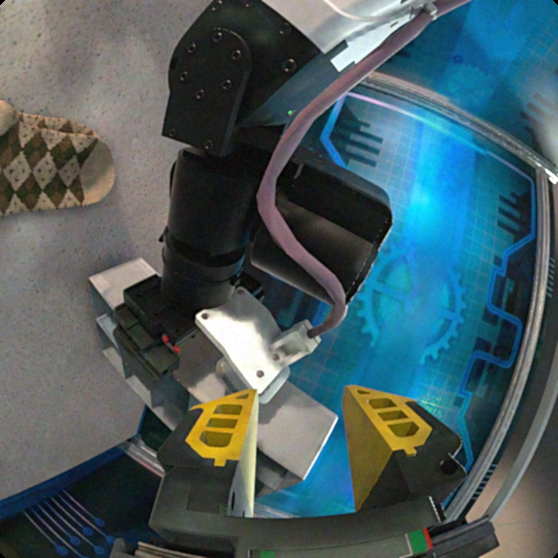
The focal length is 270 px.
### Along the viewing direction, how far away is the surface at (85, 290) (centimeters)? No need to be exact.
29 centimetres

### How far away from the viewer does the argyle sock at pixel (40, 122) sit (centimeters)? No need to be exact.
14 centimetres

### How far is the surface at (389, 267) from me, looking through this camera (centimeters)? No need to be exact.
56 centimetres

